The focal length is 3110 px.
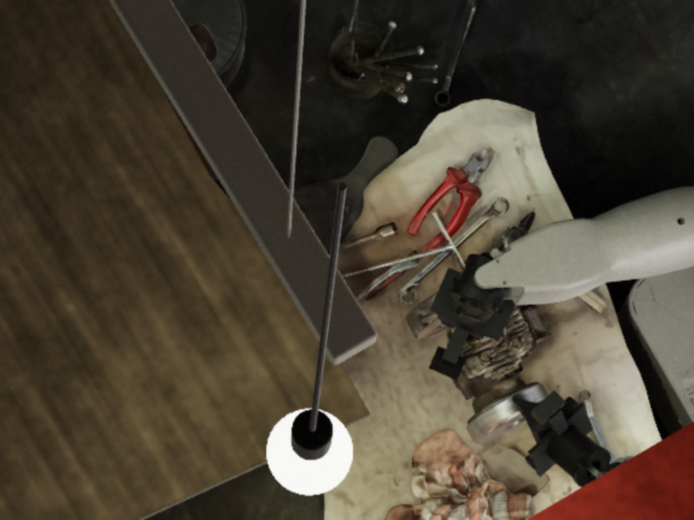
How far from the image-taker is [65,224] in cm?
367.3

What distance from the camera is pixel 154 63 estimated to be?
3.100 metres

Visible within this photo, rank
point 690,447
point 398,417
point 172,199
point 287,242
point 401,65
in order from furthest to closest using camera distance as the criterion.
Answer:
point 401,65 → point 398,417 → point 172,199 → point 690,447 → point 287,242

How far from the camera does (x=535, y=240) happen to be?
13.225 ft

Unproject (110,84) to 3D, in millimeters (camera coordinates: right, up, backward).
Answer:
(-283, 209, -3716)

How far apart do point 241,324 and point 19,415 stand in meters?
0.279

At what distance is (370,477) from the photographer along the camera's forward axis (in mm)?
4445

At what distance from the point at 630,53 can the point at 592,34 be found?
69 millimetres

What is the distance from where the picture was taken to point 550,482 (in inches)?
175.29

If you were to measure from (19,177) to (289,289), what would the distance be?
0.719 metres

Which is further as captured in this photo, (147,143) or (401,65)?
(401,65)

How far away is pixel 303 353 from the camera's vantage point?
3.645m

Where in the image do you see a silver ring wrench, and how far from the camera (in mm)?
[413,282], 4495 mm

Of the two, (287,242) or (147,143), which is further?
(147,143)

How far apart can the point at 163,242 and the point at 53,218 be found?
13.3cm

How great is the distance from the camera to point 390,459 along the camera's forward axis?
445.3 cm

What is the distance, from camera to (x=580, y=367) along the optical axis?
4.494 m

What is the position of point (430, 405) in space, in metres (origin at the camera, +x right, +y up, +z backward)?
(0.121, -0.209, -4.474)
